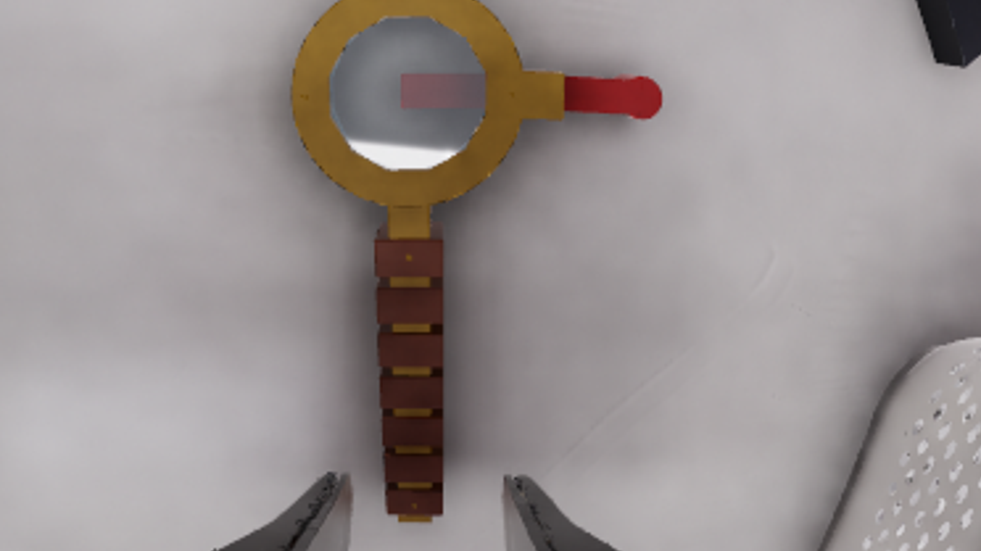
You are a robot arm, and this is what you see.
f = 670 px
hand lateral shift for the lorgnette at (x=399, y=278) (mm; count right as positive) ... -8
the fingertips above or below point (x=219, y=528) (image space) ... above
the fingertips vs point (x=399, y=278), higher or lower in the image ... lower
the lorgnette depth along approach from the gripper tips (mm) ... 31
